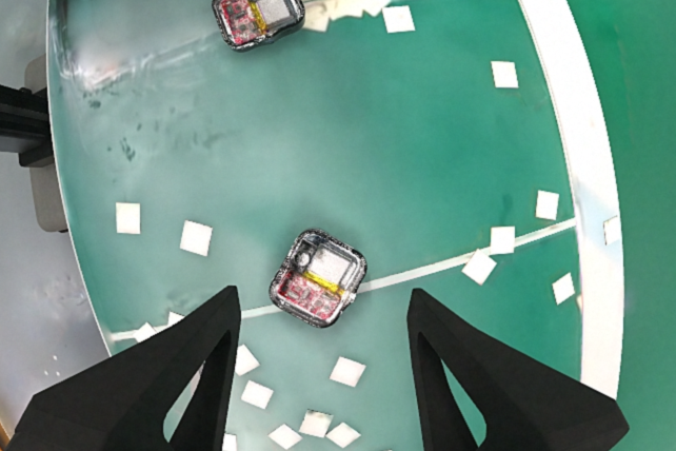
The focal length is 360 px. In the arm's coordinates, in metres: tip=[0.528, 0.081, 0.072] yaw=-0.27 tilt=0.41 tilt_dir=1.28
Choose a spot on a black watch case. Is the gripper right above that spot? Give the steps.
Black watch case: at (318, 266)
Spot straight below the gripper: (322, 262)
Gap right in the image ≈ -0.002 m
Gap up in the image ≈ -0.003 m
Image right, in the arm's axes = (cos(yaw), sin(yaw)) = (cos(-0.27), sin(-0.27)) = (0.964, -0.267)
Image up, in the arm's axes = (-sin(yaw), cos(yaw)) = (0.267, 0.964)
Move = gap right × image right + gap up × image up = -0.002 × (0.964, -0.267) + (-0.003) × (0.267, 0.964) = (-0.003, -0.002) m
Goal = tip + move = (0.528, 0.081) + (-0.003, -0.002) = (0.525, 0.079) m
Length of the move = √((-0.003)² + (-0.002)²) = 0.004 m
Lined up (within 0.02 m)? 0.004 < 0.02, so yes
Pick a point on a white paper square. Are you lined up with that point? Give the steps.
White paper square: at (338, 433)
Spot straight below the gripper: (322, 262)
Gap right in the image ≈ 0.012 m
Gap up in the image ≈ -0.110 m
Image right, in the arm's axes = (cos(yaw), sin(yaw)) = (cos(-0.27), sin(-0.27)) = (0.964, -0.267)
Image up, in the arm's axes = (-sin(yaw), cos(yaw)) = (0.267, 0.964)
Move = gap right × image right + gap up × image up = 0.012 × (0.964, -0.267) + (-0.110) × (0.267, 0.964) = (-0.018, -0.109) m
Goal = tip + move = (0.528, 0.081) + (-0.018, -0.109) = (0.510, -0.028) m
Length of the move = √((-0.018)² + (-0.109)²) = 0.110 m
Lined up (within 0.02 m)? 0.110 ≥ 0.02, so no
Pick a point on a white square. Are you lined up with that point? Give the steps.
White square: at (503, 235)
Spot straight below the gripper: (322, 262)
Gap right in the image ≈ 0.099 m
Gap up in the image ≈ 0.013 m
Image right, in the arm's axes = (cos(yaw), sin(yaw)) = (cos(-0.27), sin(-0.27)) = (0.964, -0.267)
Image up, in the arm's axes = (-sin(yaw), cos(yaw)) = (0.267, 0.964)
Move = gap right × image right + gap up × image up = 0.099 × (0.964, -0.267) + 0.013 × (0.267, 0.964) = (0.099, -0.014) m
Goal = tip + move = (0.528, 0.081) + (0.099, -0.014) = (0.627, 0.067) m
Length of the move = √(0.099² + (-0.014)²) = 0.100 m
Lined up (within 0.02 m)? 0.100 ≥ 0.02, so no
